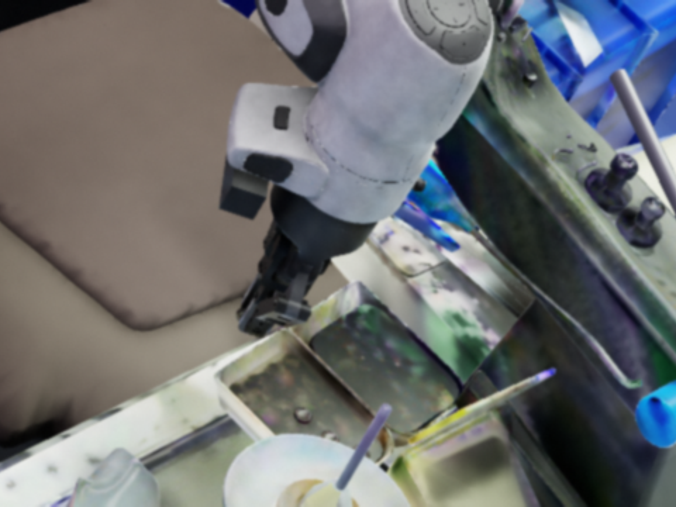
camera to the spot at pixel column 457, row 445 distance pls
In camera coordinates, the spot at pixel column 457, row 445 has a depth of 2.23m.
I'd like to know the distance between the spot at pixel column 478, row 276 and the spot at pixel column 503, row 217.
A string stretched from the spot at pixel column 478, row 276 to the spot at pixel column 503, row 217 would measure 0.09m.
which one is more distant the spot at pixel column 503, row 217 or the spot at pixel column 578, row 2
Between the spot at pixel column 503, row 217 and the spot at pixel column 578, row 2, the greater distance from the camera belongs to the spot at pixel column 578, row 2.
I want to know how far the spot at pixel column 110, row 349 is from the spot at pixel column 578, row 2.
As the crow flies, the spot at pixel column 110, row 349 to the spot at pixel column 578, row 2 is 0.81m.
From where this photo was taken, how far away is the spot at pixel column 478, row 276?
Looking through the camera, the spot at pixel column 478, row 276 is about 2.32m away.
what is distance of the spot at pixel column 110, row 349 to the camera
From the viewpoint of this photo, the spot at pixel column 110, row 349 is 2.51m away.
What is the distance between the camera and the spot at pixel column 85, row 214?
Seen from the camera, the spot at pixel column 85, row 214 lies at a depth of 2.58m.
Range to the spot at pixel column 471, row 303?
Along the camera's viewing axis, the spot at pixel column 471, row 303 is 2.36m out.
